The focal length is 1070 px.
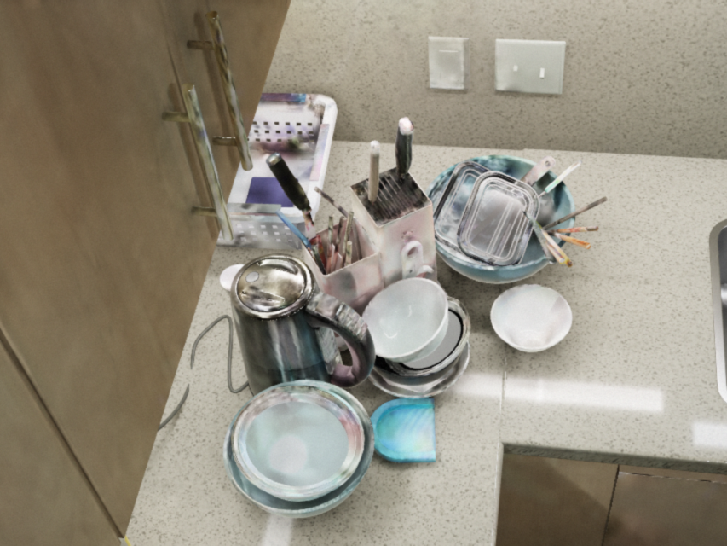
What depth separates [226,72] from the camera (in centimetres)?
104.1

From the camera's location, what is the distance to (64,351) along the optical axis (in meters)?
0.800

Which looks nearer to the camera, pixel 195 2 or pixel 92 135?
pixel 92 135

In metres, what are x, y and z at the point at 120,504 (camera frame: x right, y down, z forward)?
(-0.212, 0.202, 0.935)

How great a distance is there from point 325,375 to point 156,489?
1.018 feet

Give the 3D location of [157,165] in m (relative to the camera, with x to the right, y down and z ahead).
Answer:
(-0.185, -0.097, 0.964)

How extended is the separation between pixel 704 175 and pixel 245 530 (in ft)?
3.395

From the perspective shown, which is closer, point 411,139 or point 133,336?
point 133,336

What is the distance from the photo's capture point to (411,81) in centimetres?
193.9

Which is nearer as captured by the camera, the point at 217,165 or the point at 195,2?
the point at 195,2

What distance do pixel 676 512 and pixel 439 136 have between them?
79.7 centimetres

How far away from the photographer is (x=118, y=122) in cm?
87.0

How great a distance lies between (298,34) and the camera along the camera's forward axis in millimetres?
1894

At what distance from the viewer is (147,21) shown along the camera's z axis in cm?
91.6

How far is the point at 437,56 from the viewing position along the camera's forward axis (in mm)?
1877

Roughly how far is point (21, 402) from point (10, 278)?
91mm

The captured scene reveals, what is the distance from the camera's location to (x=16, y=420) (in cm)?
73.6

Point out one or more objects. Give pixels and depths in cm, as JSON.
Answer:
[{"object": "dark handled knife", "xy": [403, 161], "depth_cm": 163.3}, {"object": "white bowl", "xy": [528, 327], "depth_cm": 176.2}, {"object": "small pale bowl", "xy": [424, 320], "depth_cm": 172.0}, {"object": "pale blue plate", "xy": [291, 449], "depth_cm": 153.7}, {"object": "electric kettle", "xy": [291, 316], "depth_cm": 153.1}, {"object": "clear lid", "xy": [499, 221], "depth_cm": 178.3}]
